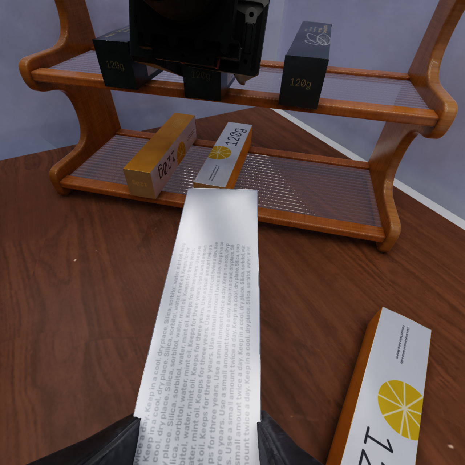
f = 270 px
What's the left/right, up/down, in/out move that gets the jaws onto the black toothpaste box at (x=299, y=72)? Give it in cm.
7.4 to the right, 14.1 up and 21.8 forward
For the TCP to reach the white toothpaste box at (x=234, y=144), what translation is needed in the TCP frame? Give it in cm.
1.5 to the right, 7.0 up and 37.0 forward
